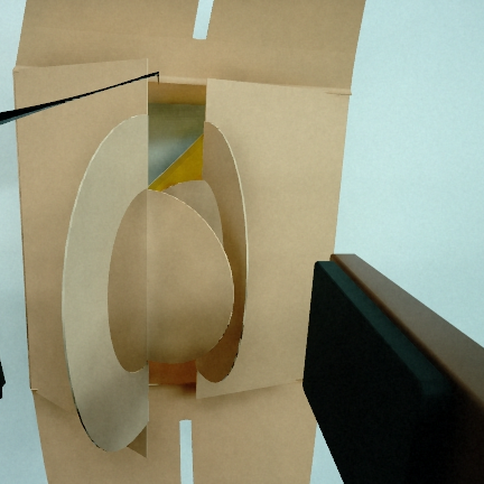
With respect to the gripper, is the surface at (285, 236) located on the left or on the right?
=> right
tool tip to the surface at (268, 459), in tool frame
Give it in millimeters.
=> right: 33 mm, down: 69 mm, forward: 42 mm
Would a 110 mm advance of the TCP along its approach vector fall short of the surface at (285, 236)? Answer yes or no.
=> no
